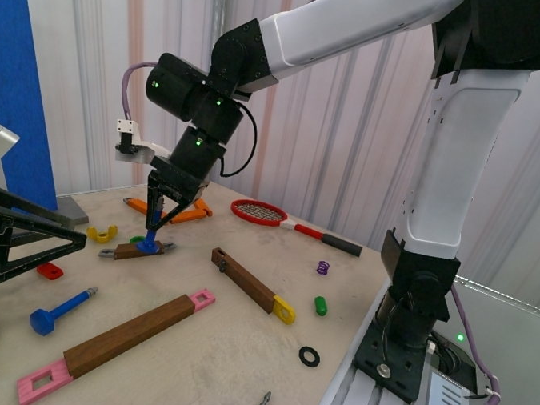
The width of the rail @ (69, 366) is 0.03 m.
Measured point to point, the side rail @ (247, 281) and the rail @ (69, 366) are 0.23 m apart.
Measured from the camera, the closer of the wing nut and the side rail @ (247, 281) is the side rail.
